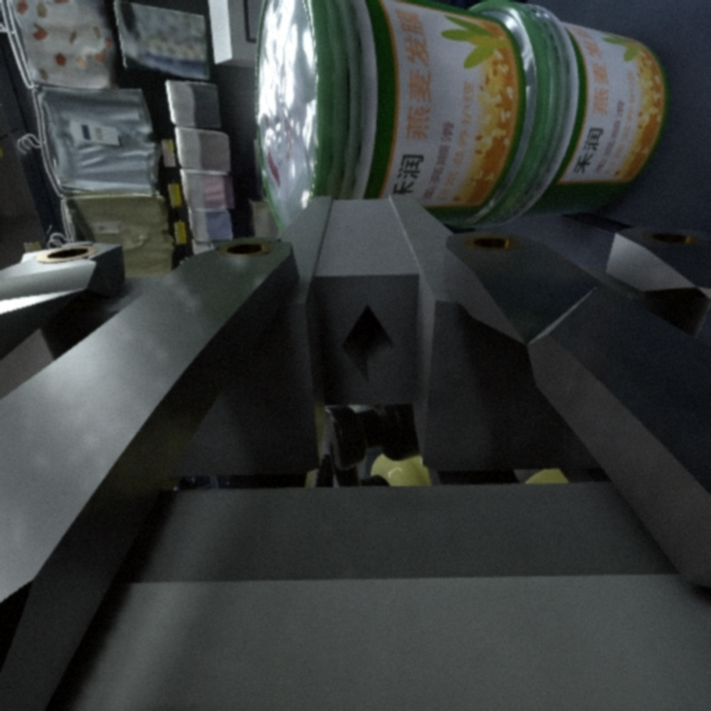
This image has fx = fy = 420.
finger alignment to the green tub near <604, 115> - 4.4 inches right; 1.1 inches up
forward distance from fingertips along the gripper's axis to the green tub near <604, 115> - 4.4 inches
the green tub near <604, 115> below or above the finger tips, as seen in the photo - above
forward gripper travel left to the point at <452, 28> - 3.5 inches
